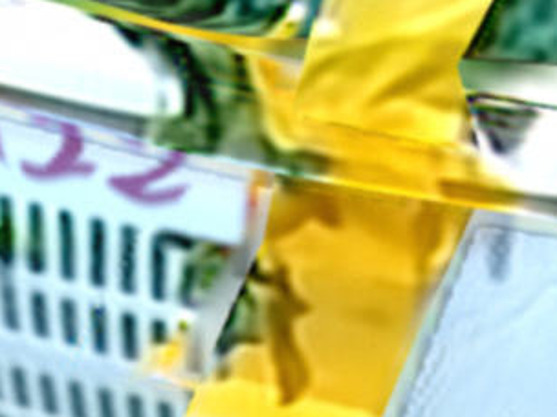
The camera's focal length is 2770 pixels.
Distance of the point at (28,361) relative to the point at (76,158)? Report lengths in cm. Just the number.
13.0
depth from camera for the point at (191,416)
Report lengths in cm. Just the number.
94.5
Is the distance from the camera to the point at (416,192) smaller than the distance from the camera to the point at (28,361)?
yep
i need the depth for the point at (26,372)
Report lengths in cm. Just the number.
101.0
